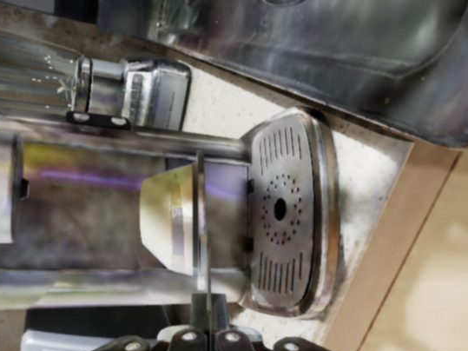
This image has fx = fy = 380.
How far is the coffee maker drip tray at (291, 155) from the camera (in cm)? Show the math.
Actual span ≈ 15.1 cm
Opposite edges: (280, 306), (282, 117)
Apparent span = √((282 − 280)² + (306 − 117)²) = 189 px
Depth = focal length × actual span ÷ apparent span = 380 × 15.1 ÷ 189 = 30.4 cm
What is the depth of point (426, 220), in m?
0.332
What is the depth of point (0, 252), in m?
0.278
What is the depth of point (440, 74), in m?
0.142
